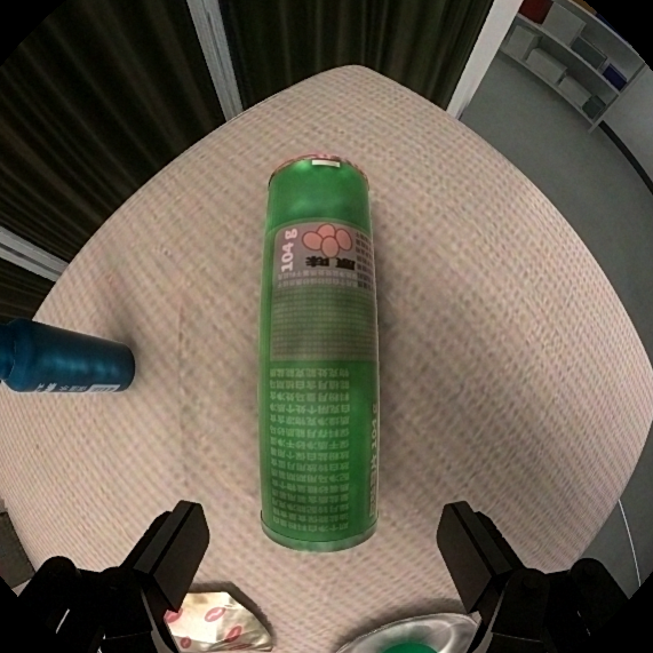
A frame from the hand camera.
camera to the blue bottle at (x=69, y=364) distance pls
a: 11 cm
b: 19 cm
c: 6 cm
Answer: a
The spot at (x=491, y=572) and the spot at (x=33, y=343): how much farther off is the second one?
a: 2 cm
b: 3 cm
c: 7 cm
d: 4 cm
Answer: d
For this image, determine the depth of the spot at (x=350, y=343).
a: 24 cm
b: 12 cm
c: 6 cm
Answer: b
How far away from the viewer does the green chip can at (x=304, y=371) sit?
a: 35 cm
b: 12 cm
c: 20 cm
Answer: b
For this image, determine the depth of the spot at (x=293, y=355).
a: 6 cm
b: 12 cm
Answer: b
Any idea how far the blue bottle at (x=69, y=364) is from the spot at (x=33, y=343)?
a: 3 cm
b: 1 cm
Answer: a
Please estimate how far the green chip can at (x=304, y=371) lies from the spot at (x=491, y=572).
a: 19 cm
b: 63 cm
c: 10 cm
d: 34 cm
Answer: c
